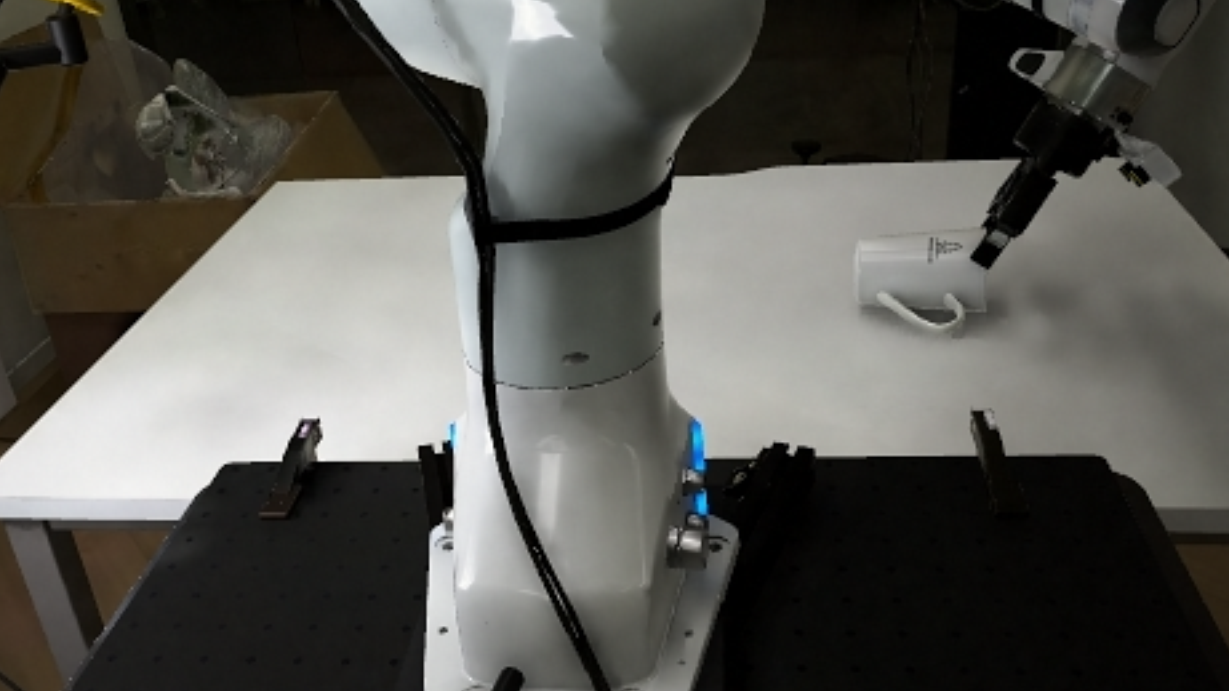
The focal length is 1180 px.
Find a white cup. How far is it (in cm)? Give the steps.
Location: (918, 268)
Edge pixels: (853, 281), (986, 281)
Apparent size = 986 - 853 = 133 px
True size ≈ 12.8 cm
Depth = focal length × true size / apparent size = 1180 × 12.8 / 133 = 113.6 cm
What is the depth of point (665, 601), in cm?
62.7
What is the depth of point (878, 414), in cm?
104.8
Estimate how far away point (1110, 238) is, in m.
1.342
